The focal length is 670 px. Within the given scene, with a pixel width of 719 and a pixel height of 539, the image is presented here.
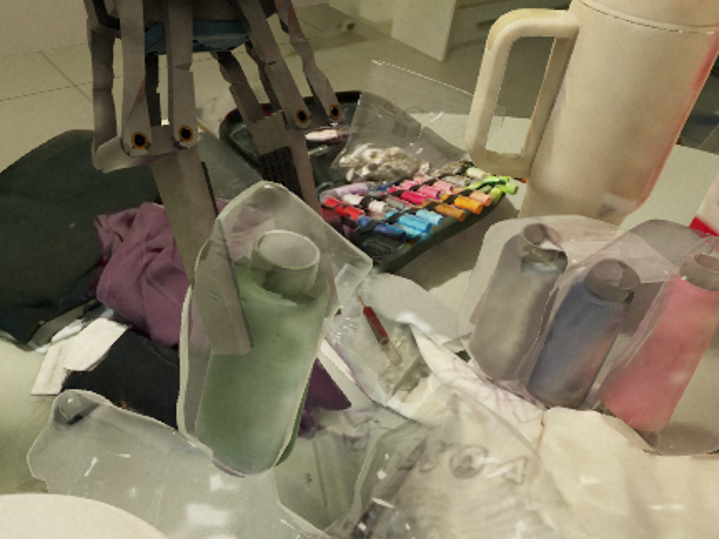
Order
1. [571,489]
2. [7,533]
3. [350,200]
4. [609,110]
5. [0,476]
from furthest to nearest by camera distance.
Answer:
1. [350,200]
2. [609,110]
3. [0,476]
4. [571,489]
5. [7,533]

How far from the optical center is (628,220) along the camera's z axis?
0.743 metres

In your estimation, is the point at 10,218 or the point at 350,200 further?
the point at 350,200

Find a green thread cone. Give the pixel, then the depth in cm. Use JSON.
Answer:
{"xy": [223, 406], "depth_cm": 26.8}

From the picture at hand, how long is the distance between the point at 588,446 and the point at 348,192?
1.187 feet

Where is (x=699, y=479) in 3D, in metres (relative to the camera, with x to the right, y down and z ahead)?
(0.204, 0.127, 0.421)

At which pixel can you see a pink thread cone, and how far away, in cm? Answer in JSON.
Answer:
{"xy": [711, 318], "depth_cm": 40.5}

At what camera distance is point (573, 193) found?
1.734ft

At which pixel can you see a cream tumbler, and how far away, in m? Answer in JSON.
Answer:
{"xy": [643, 77], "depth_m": 0.464}

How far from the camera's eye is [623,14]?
1.476 ft

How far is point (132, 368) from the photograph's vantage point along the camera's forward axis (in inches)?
18.86

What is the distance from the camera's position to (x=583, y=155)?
510 mm

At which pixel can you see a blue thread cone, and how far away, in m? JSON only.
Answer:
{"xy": [585, 333], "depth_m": 0.430}

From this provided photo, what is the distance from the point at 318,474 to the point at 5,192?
1.233 ft

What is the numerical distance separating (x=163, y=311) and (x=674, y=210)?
575mm

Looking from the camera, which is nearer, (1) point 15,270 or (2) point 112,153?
(2) point 112,153

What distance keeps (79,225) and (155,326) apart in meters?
0.142

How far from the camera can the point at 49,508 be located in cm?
12.1

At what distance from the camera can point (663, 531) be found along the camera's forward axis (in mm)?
378

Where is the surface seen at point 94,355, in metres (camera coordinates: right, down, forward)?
(-0.200, 0.064, 0.496)

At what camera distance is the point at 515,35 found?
1.572 feet
